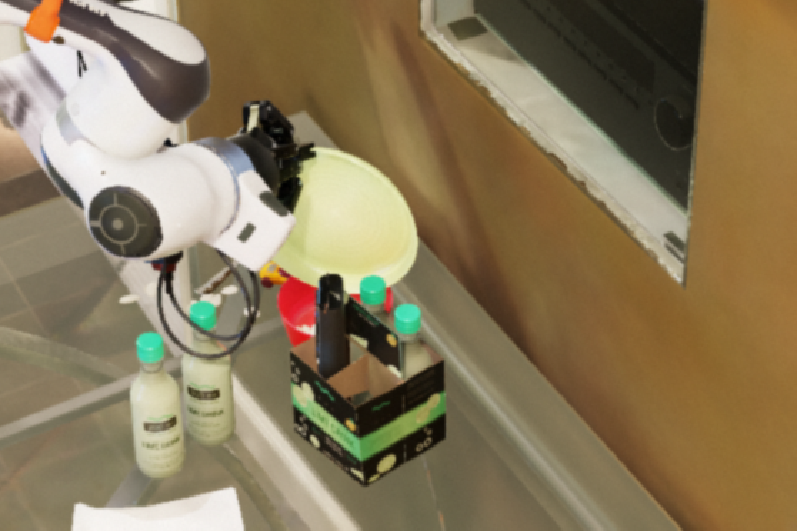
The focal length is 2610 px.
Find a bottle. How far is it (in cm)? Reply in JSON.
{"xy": [219, 413], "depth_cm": 258.2}
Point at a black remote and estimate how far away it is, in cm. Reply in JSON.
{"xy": [324, 356], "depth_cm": 252.4}
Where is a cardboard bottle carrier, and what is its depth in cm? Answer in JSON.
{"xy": [333, 431], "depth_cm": 255.7}
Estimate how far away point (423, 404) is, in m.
2.556
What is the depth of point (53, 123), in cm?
235.8
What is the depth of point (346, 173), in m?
2.624
